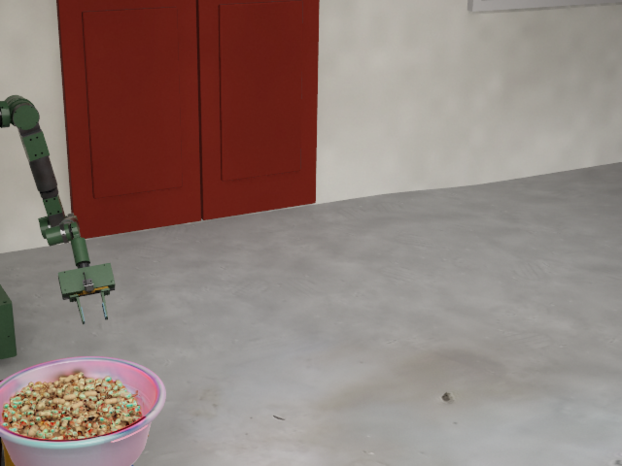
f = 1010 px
The spot at pixel (146, 390) appears at a camera distance of 2.40 meters.
The distance separating the pink plastic basin at (119, 445) and the spot at pixel (146, 390) is roughly 0.23 meters.
The distance of the spot at pixel (72, 271) from the spot at pixel (0, 389) is about 0.68 meters.
